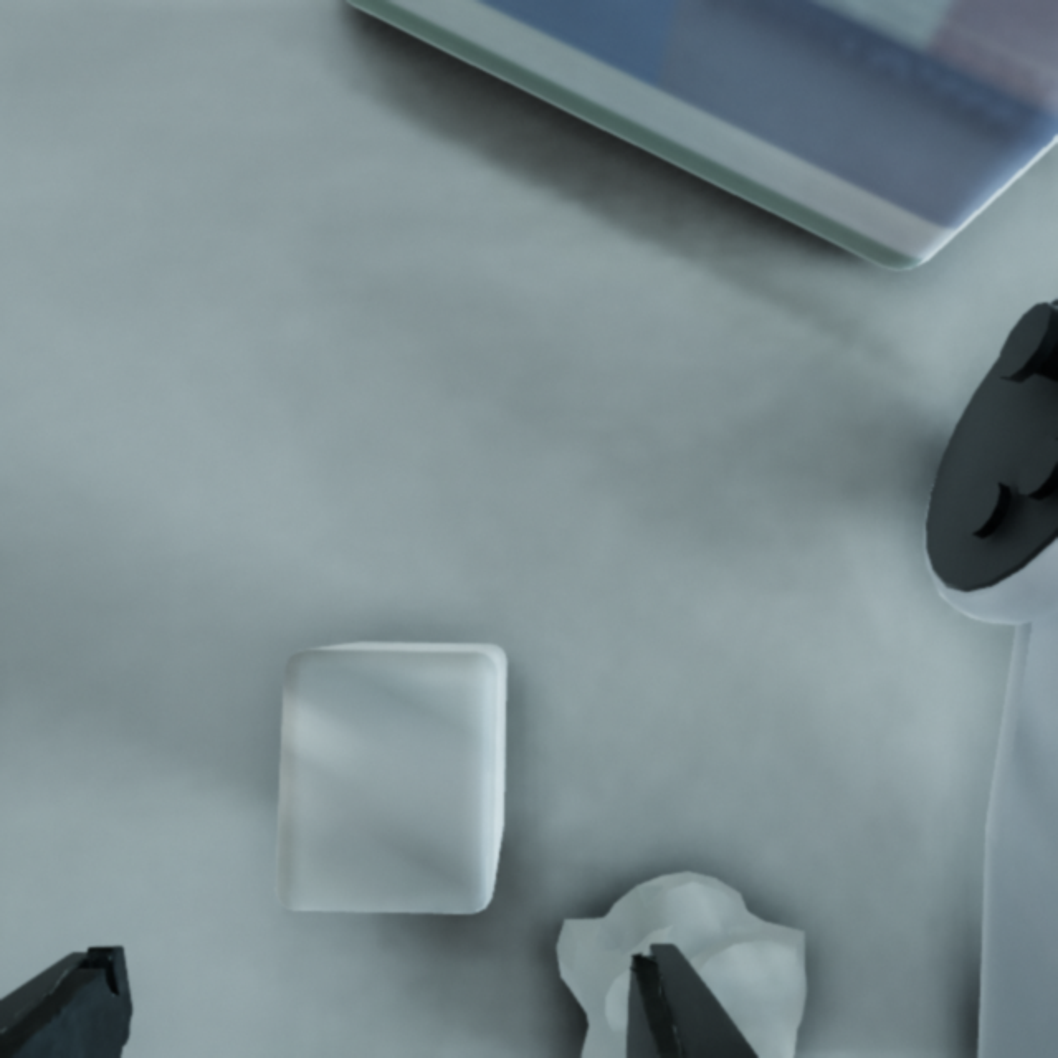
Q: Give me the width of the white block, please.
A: 3.0 centimeters
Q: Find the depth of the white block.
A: 12.4 centimeters
